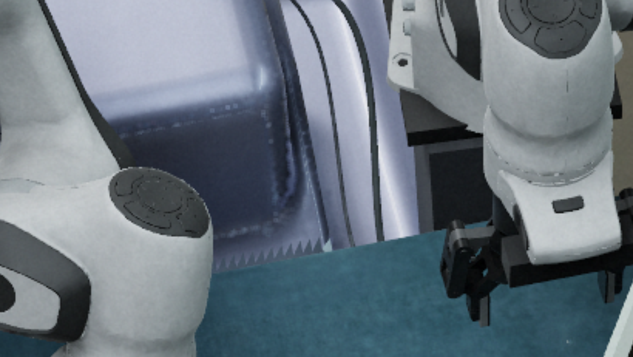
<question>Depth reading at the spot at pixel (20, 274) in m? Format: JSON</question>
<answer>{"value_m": 2.92}</answer>
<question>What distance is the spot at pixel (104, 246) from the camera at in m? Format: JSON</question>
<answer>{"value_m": 2.91}</answer>
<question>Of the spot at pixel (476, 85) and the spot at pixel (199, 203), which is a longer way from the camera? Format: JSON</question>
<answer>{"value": "spot at pixel (476, 85)"}</answer>
